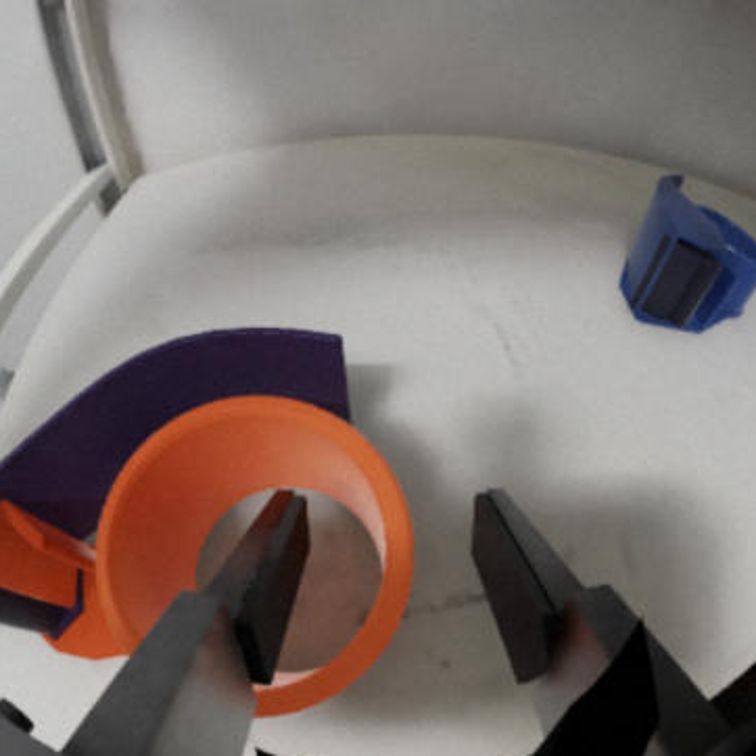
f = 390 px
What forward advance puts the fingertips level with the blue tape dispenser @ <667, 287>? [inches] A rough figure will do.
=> 4 in or so.
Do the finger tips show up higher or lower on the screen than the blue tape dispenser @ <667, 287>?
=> In the image, the finger tips appear lower than the blue tape dispenser @ <667, 287>.
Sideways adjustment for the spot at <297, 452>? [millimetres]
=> Best guess: 25 mm left.
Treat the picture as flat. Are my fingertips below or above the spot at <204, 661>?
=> The fingertips appear above the spot at <204, 661> in the picture.
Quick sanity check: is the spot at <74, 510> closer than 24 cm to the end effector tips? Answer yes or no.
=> Yes.
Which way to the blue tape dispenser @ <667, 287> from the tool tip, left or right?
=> My answer: right.
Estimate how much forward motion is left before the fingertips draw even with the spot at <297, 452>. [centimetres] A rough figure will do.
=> About 2 cm, forward only.
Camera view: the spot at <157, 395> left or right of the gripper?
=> Looks like left.
